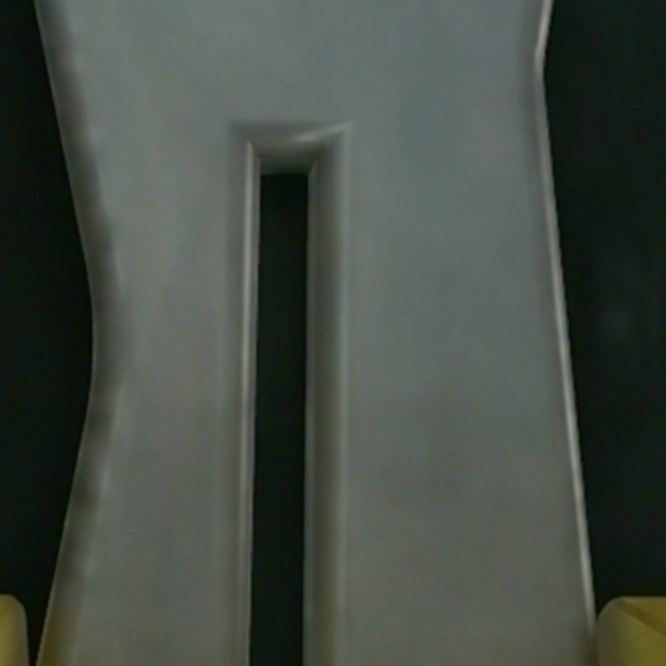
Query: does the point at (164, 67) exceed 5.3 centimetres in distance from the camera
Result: Yep
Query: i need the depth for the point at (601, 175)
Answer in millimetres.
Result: Roughly 110 millimetres.
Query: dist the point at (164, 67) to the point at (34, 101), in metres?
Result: Close to 0.022 metres.
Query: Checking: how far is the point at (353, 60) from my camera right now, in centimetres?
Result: 8.2 centimetres or so.
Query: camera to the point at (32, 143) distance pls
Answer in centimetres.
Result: About 10.1 centimetres.
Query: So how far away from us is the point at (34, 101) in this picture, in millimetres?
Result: It's about 101 millimetres away.
